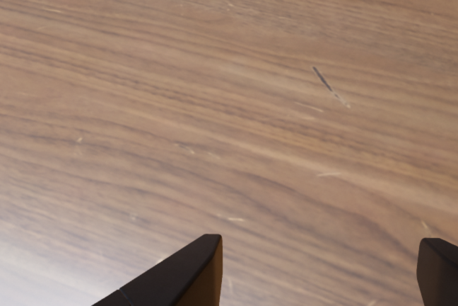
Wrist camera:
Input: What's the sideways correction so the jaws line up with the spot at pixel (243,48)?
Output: It's 3.2 cm left.
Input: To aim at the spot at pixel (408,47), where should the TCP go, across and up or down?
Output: 7.9 cm right and 2.9 cm up, then it's aligned.
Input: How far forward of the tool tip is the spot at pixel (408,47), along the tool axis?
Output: About 23.0 cm, forward only.
